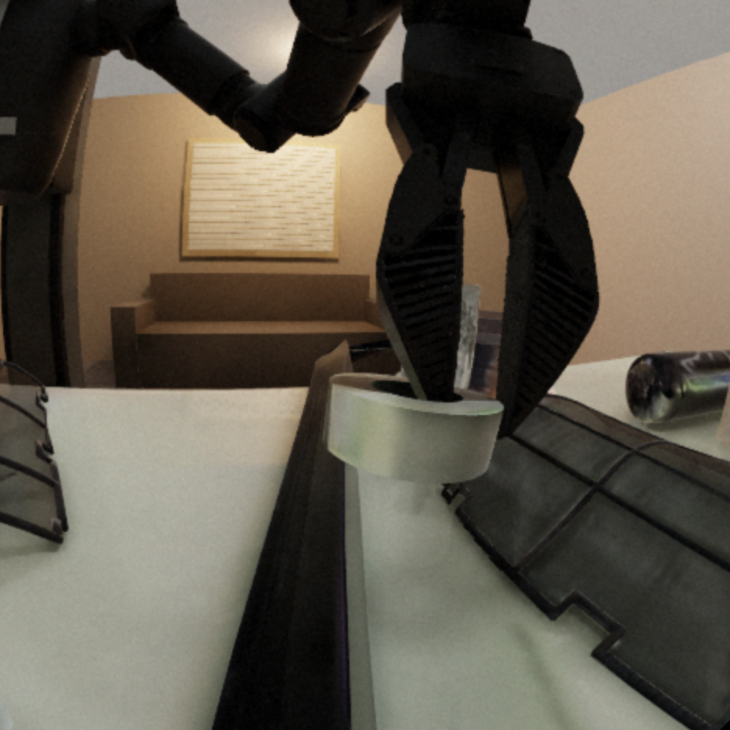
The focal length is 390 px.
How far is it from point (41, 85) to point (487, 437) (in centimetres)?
62.1

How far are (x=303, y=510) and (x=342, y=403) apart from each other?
10.0cm

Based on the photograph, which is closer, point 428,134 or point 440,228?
point 440,228

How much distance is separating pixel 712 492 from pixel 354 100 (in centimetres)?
49.4

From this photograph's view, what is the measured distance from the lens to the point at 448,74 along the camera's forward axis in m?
0.12

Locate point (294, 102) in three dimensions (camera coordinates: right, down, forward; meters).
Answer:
(-0.068, -0.259, 0.319)

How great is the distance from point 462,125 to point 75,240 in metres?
0.76

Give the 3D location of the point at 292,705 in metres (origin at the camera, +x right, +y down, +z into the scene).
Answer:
(-0.016, 0.091, 0.074)

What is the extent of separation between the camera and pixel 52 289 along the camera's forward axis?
0.53 meters

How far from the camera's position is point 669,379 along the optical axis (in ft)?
0.98

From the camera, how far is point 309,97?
0.30m

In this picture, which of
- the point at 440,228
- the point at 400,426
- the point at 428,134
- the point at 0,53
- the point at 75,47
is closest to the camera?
the point at 400,426

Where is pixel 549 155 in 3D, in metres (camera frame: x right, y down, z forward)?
(0.079, -0.084, 0.134)

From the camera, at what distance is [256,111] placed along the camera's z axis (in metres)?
0.37

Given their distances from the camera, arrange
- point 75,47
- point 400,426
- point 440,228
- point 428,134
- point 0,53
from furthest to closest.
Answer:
point 75,47, point 0,53, point 428,134, point 440,228, point 400,426

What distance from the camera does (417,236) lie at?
0.12 m

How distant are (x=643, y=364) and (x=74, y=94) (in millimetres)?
812

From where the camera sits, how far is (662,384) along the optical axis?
30.5cm

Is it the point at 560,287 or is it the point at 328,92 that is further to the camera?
the point at 328,92

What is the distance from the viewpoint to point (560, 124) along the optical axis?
0.13 metres

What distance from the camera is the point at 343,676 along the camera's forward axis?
0.07m

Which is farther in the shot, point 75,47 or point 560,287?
point 75,47

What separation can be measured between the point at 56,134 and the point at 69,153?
5.58 inches
